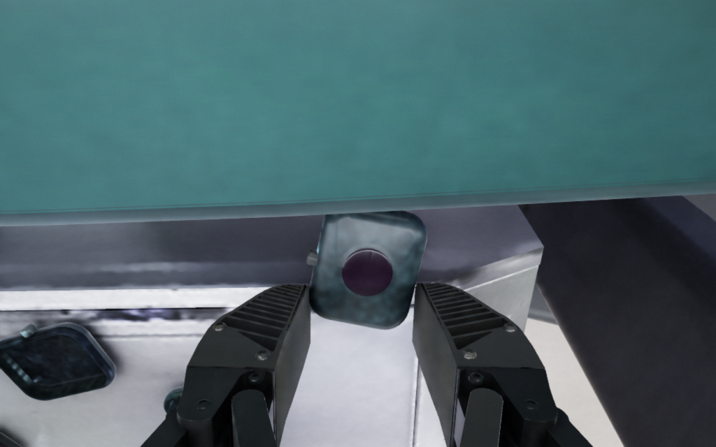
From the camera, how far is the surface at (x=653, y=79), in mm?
Around 121 millimeters.
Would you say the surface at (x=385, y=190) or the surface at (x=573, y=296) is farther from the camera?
I think the surface at (x=573, y=296).
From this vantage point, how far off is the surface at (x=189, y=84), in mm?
Roughly 121 millimeters.
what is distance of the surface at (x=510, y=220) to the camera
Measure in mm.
Depth: 246 millimeters.
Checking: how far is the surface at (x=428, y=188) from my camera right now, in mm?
About 137 millimeters from the camera.
